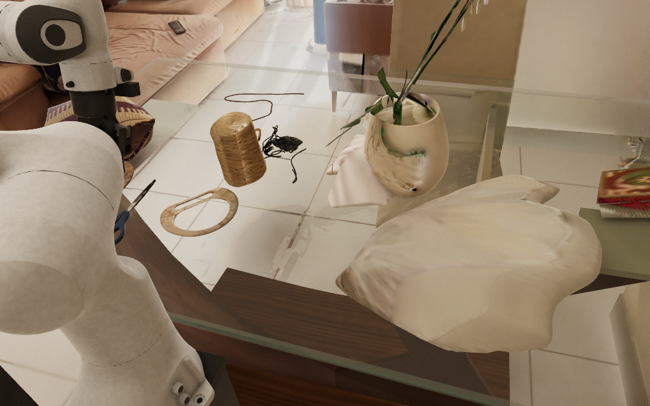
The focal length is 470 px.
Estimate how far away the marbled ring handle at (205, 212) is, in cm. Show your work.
True size ≈ 16.1 cm
Endpoints: (164, 229), (237, 200)
Size in pixels = √((237 − 164)² + (229 − 200)²) = 79 px
Depth = focal length × true size ÷ size in pixels = 470 × 16.1 ÷ 79 = 95.8 cm
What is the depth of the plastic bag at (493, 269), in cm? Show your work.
True size ≈ 27.2 cm
Endpoints: (409, 210), (554, 312)
Size in pixels = √((554 − 409)² + (312 − 210)²) = 177 px
Depth = focal length × true size ÷ size in pixels = 470 × 27.2 ÷ 177 = 72.2 cm
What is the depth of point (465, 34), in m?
1.510
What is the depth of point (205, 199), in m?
1.022
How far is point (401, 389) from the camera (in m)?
1.327
